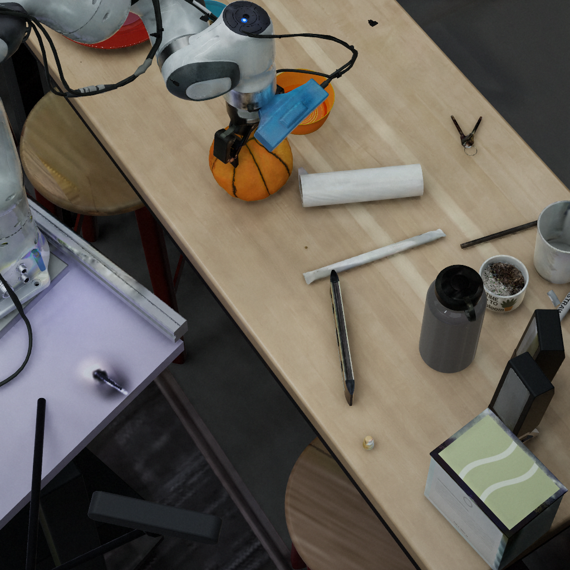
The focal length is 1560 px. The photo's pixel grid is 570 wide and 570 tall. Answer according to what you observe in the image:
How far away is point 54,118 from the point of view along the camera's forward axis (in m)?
3.107

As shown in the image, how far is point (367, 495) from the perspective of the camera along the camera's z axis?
2.402 metres

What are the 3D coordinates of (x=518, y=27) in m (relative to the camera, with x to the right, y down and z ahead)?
(0.606, -0.668, 4.048)

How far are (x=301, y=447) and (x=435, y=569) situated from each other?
3.830 ft

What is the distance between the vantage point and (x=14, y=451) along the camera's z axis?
249.6 cm

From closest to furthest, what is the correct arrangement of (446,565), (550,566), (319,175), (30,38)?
(446,565), (319,175), (30,38), (550,566)

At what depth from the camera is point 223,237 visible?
259.8 cm

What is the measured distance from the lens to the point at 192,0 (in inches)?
91.14

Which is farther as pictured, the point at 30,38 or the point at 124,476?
the point at 124,476

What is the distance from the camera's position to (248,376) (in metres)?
3.545

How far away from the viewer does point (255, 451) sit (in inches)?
136.05

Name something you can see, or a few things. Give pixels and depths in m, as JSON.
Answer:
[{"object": "long black rod", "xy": [348, 373], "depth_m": 2.427}, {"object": "long white stick", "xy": [395, 249], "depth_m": 2.572}, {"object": "white pot", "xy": [511, 288], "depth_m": 2.504}, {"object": "white roll", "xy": [377, 187], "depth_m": 2.594}, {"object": "black box", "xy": [512, 393], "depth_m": 2.321}]

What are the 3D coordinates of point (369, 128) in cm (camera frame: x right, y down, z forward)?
(14.7, -27.2, 270.8)

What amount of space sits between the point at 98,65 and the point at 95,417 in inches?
25.84

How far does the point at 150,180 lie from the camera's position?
8.713 ft

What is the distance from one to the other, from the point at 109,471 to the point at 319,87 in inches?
35.64

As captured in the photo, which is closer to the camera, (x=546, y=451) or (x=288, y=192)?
(x=546, y=451)

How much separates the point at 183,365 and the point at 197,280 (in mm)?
224
